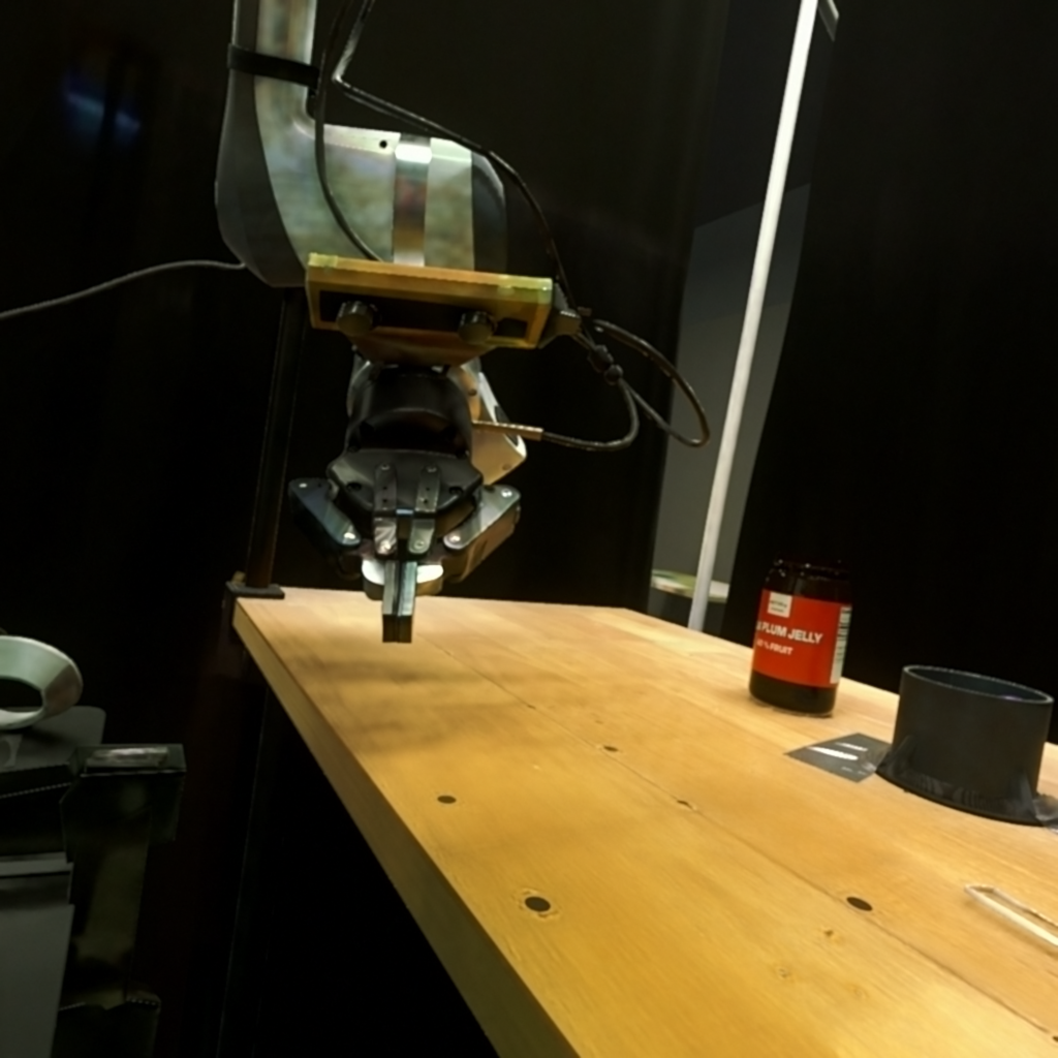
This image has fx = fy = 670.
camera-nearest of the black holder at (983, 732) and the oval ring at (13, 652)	the oval ring
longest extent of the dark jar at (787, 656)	128 millimetres
